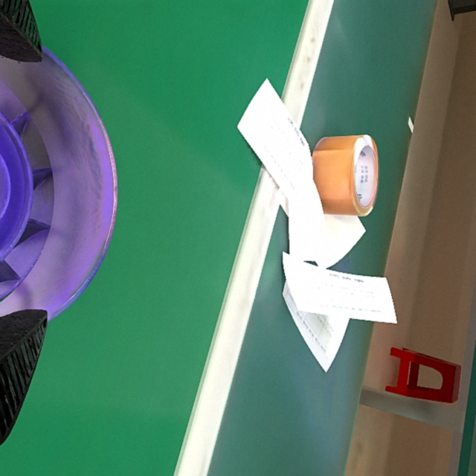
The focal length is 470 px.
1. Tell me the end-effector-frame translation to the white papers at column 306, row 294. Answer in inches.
right 5.0 in, down 4.6 in and forward 13.6 in
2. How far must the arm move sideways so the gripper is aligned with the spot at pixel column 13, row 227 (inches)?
left 1.7 in
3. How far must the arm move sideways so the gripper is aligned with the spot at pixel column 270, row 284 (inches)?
right 3.4 in
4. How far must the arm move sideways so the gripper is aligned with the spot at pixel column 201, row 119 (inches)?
right 0.9 in
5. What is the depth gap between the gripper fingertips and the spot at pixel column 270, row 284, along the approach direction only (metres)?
0.338 m
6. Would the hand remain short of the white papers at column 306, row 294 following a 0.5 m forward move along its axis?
no
